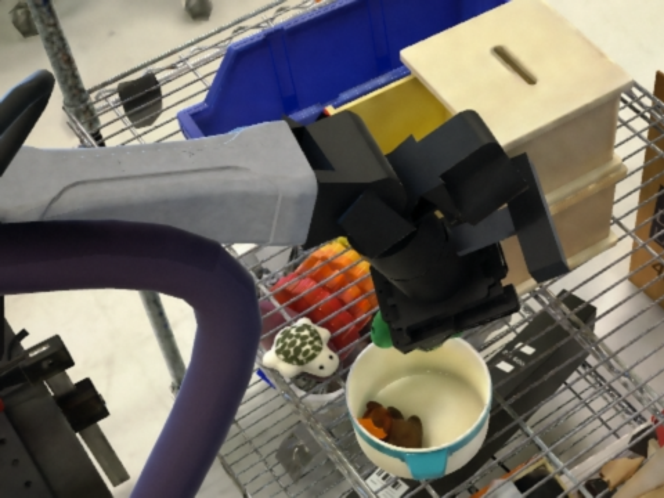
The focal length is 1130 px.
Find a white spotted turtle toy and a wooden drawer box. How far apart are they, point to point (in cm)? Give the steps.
White spotted turtle toy: at (311, 347), depth ~ 104.1 cm
Wooden drawer box: at (578, 216), depth ~ 107.6 cm
Gap across the image ~ 27.8 cm
Depth gap = 107.6 - 104.1 = 3.5 cm
Total distance = sqrt(gap across the image**2 + depth gap**2) = sqrt(27.8**2 + 3.5**2) = 28.0 cm
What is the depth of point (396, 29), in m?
1.24
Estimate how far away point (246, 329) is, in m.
0.34
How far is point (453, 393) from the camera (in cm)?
103.1
